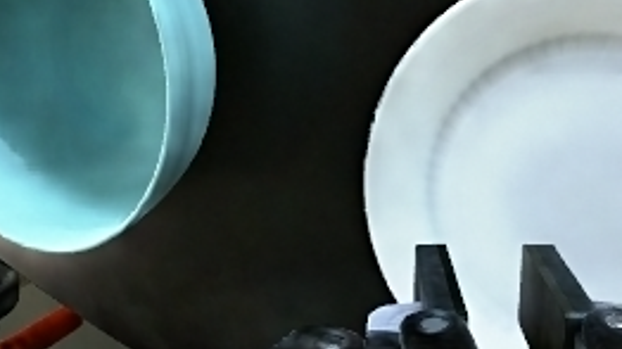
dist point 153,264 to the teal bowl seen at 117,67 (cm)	10.9
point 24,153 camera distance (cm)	38.9
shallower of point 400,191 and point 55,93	point 400,191
